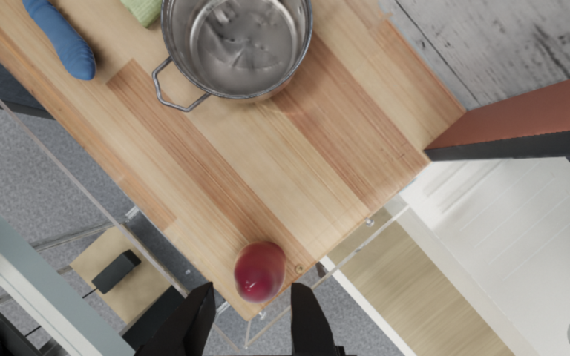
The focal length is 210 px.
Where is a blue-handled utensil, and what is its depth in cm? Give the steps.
Position in the image: (73, 61)
Opposite edges: (51, 43), (73, 28)
Size in the image = √((73 − 51)² + (43 − 28)²) = 27 px
Actual size ≈ 1.9 cm
Distance from the camera = focal length × actual size ÷ size in the image = 210 × 1.9 ÷ 27 = 14.8 cm
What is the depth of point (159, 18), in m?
0.16
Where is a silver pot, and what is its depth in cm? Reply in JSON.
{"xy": [269, 46], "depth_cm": 16.3}
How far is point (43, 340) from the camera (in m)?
0.80
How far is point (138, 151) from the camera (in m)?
0.17
